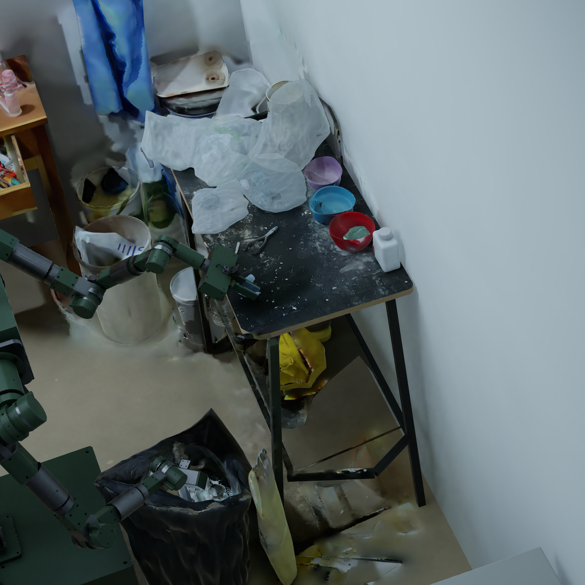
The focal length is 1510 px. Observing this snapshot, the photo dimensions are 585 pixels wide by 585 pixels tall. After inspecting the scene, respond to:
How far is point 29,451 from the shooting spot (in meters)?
5.157

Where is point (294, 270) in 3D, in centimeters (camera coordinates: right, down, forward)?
(0.6, -6.2, 429.3)

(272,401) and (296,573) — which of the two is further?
(296,573)

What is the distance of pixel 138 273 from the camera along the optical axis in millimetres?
4181

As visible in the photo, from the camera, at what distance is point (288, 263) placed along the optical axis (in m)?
4.318

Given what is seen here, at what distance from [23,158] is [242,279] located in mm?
1329

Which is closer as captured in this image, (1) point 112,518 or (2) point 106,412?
(1) point 112,518

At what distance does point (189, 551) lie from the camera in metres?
4.454

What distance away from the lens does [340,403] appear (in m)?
5.153

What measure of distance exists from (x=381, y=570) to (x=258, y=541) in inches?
16.02

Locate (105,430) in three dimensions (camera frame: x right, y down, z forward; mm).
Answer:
(-643, 474, 5188)

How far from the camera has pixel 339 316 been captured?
16.366 ft

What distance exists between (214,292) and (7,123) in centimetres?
135.2

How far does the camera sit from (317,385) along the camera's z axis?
4778 millimetres

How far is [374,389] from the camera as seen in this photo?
5.182 metres

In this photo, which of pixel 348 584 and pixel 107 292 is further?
pixel 107 292

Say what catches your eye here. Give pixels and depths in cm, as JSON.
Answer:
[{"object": "red bowl", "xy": [337, 231], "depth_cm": 435.4}, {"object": "translucent plastic bag", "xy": [230, 199], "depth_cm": 450.9}, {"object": "blue bowl", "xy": [342, 200], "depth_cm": 444.0}]

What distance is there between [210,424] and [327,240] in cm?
68.2
